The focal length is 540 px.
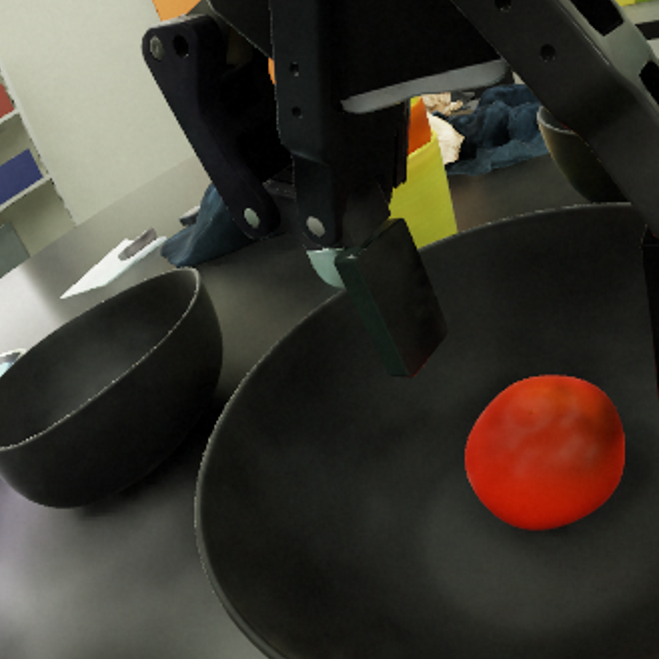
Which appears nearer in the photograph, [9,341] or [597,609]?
[597,609]

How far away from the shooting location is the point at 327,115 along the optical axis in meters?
0.094

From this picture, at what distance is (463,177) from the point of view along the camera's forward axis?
43.7 cm

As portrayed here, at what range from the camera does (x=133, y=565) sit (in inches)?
8.55

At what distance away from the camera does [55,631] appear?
0.198 metres

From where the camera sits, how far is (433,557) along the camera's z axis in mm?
156

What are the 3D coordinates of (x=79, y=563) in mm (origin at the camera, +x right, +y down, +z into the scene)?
(-126, 116, 232)

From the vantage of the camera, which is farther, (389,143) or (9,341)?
(9,341)

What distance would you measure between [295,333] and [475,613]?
0.107 m

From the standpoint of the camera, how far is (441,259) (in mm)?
196

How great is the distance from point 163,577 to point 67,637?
2.27 inches

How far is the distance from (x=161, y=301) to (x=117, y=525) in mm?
156

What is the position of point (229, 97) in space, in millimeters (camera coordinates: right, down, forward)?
(-28, -60, 131)

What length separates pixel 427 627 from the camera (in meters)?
0.131

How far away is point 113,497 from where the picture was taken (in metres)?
0.267

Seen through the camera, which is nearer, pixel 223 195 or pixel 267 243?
pixel 223 195

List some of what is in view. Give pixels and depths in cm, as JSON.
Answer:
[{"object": "black bowl", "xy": [145, 401], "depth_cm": 22.8}, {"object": "red ball", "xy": [549, 479], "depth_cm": 12.4}]

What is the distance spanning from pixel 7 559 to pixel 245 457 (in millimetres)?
216
